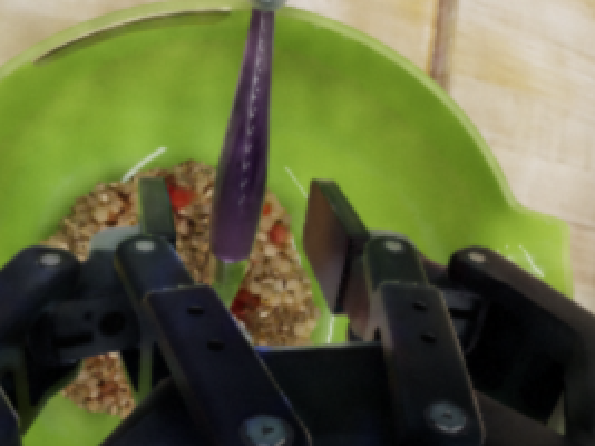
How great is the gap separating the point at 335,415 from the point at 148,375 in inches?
1.36

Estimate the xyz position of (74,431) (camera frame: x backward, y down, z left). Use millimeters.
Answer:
(-216, 79, 80)

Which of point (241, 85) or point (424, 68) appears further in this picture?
point (424, 68)

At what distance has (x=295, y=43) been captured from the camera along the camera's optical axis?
0.568 ft

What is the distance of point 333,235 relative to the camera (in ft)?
0.51

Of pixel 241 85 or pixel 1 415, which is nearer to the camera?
pixel 1 415

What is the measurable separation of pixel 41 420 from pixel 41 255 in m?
0.12

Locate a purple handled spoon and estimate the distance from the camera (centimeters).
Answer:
(239, 161), 16.4 centimeters

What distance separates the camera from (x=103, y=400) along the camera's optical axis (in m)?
0.22

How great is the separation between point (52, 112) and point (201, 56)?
0.05 meters

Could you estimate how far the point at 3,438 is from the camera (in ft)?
0.23

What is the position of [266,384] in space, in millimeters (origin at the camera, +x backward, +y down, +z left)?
(-84, 22, 4)

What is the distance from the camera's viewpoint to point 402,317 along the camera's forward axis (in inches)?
4.07

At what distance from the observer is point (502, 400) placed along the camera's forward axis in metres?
0.13

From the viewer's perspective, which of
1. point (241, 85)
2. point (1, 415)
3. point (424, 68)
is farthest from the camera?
point (424, 68)

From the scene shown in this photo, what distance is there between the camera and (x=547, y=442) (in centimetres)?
8.9

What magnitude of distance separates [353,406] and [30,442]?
157mm

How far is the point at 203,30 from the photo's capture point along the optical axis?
0.545 ft
